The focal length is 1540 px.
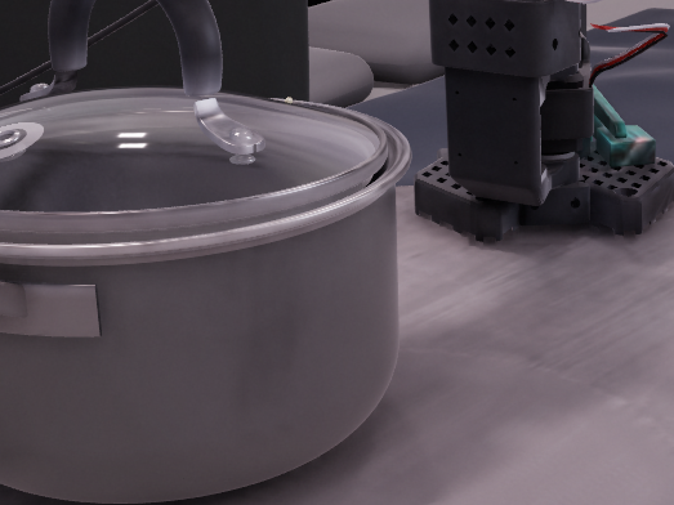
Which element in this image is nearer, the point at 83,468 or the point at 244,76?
the point at 83,468

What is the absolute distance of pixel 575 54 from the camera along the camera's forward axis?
58.1 centimetres

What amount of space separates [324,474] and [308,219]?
84 mm

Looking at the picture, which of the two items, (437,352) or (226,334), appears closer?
(226,334)

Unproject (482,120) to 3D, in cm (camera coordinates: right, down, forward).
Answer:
(5.6, -5.1, 58.9)

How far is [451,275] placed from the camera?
583 millimetres

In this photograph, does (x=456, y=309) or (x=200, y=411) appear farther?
(x=456, y=309)

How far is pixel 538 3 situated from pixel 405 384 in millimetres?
158

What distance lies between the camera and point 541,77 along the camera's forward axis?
0.582 metres

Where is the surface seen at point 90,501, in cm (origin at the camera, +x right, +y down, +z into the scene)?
(-6.6, 6.7, 41.4)

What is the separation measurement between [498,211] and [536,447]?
0.185m

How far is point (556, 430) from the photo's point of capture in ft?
1.487

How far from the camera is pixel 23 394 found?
39.7 cm

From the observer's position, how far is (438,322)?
0.538m

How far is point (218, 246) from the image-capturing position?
383 millimetres

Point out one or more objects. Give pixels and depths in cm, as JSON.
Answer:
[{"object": "saucepan", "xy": [35, 410], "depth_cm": 39.7}]

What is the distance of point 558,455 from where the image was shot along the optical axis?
1.438ft

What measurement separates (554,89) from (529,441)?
20.6cm
